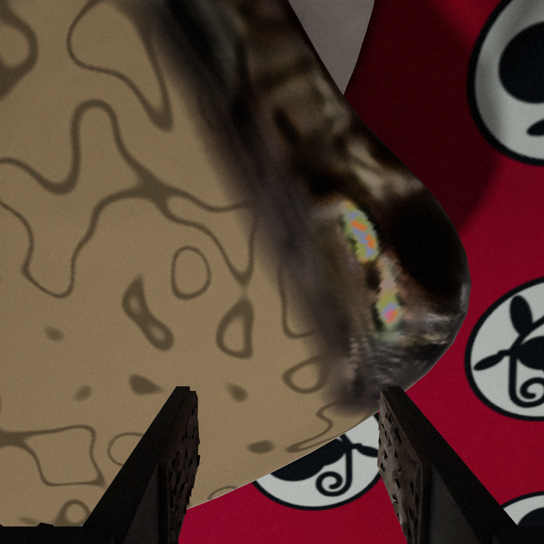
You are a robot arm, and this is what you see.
Camera-to-spot at pixel (267,386) range?
(A) 0.372m
(B) 0.250m
-> (B)
What's the camera's distance to the spot at pixel (119,267)?
(A) 0.226m
(B) 0.071m
(C) 0.104m
(D) 0.153m
-> (A)
What's the camera depth reading for the spot at pixel (322,326)?
(A) 0.231m
(B) 0.459m
-> (A)
camera to the spot at pixel (297,285) distance pls
(A) 0.224m
(B) 0.469m
-> (A)
